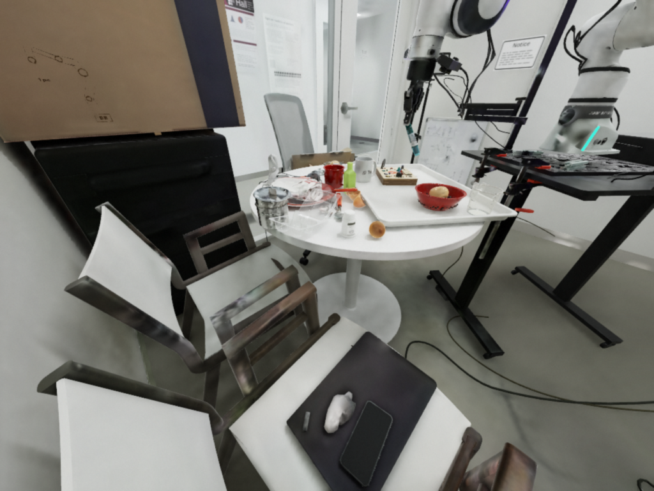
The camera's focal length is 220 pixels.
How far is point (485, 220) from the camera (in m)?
0.684
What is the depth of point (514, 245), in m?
1.913
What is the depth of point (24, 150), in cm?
85.3
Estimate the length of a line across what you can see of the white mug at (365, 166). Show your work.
Actual span ≈ 12.5 cm
Edges: (365, 156), (365, 182)
Span in the image = 182 - 156 = 26 px
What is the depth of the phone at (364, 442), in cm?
45.9
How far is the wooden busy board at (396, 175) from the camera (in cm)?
98.4
